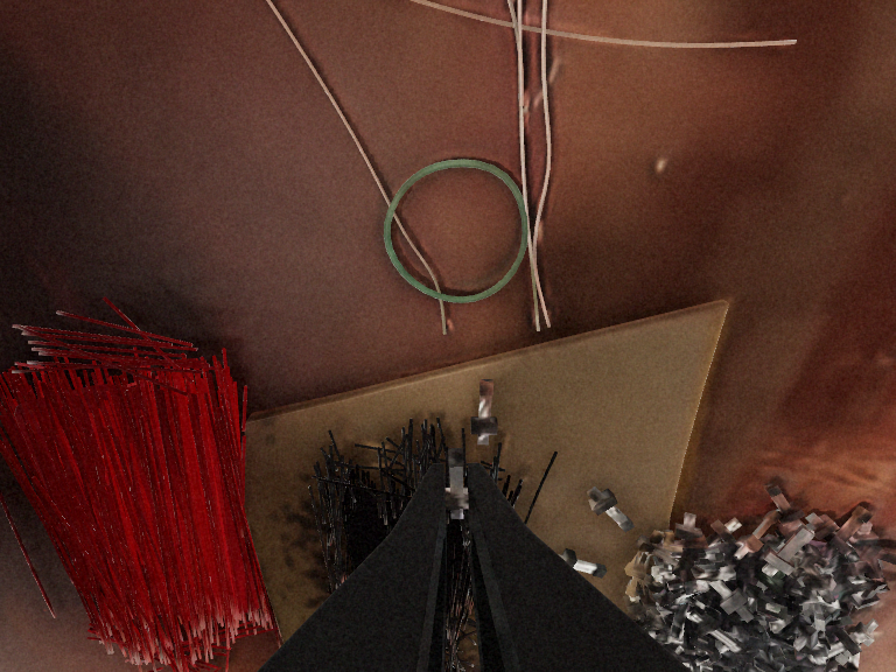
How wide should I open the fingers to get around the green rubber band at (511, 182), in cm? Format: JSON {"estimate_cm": 3.3}
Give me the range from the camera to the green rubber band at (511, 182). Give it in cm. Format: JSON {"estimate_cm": 10.3}
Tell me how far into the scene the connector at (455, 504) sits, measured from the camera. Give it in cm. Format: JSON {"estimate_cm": 10.9}
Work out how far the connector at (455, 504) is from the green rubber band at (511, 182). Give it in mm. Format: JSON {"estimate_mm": 75}
